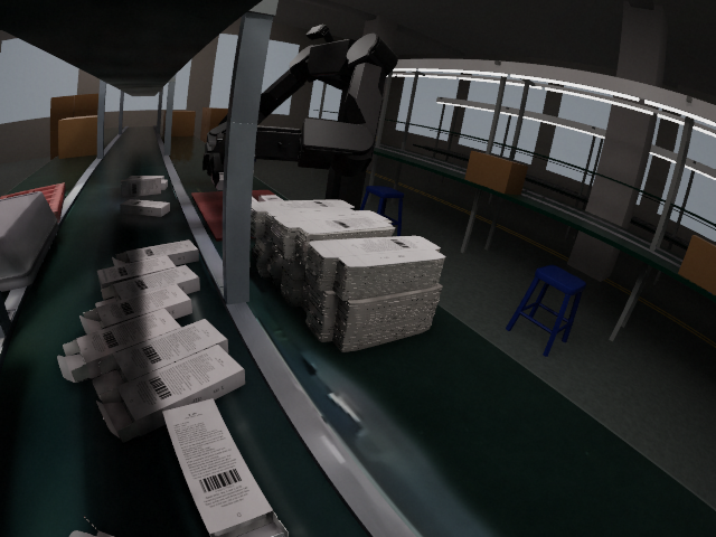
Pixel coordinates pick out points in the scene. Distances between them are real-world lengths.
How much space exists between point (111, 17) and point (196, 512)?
59.7 cm

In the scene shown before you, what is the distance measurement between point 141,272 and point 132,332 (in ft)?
0.633

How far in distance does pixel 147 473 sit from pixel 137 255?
491mm

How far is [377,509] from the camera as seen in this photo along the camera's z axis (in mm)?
283

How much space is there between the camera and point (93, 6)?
236mm

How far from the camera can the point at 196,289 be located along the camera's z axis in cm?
59.7

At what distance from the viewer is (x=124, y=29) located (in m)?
0.368

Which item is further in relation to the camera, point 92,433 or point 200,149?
point 200,149

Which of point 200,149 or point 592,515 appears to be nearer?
point 592,515

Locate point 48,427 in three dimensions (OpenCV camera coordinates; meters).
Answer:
(-0.365, 0.188, 0.262)

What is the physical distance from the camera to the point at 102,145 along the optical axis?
1.590 meters

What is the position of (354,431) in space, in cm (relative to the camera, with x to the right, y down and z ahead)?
(-0.5, 19.3, 38.1)

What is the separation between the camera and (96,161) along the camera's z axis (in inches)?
60.42

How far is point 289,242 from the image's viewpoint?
56.4cm

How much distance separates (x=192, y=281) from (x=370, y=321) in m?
0.334

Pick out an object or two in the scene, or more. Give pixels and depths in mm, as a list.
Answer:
- flat carton (297, 209): 660 mm
- white box (210, 454): 286 mm
- metal rail (328, 449): 345 mm

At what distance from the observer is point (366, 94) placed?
0.822 meters

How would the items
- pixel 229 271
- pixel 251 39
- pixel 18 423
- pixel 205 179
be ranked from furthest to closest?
1. pixel 205 179
2. pixel 229 271
3. pixel 251 39
4. pixel 18 423
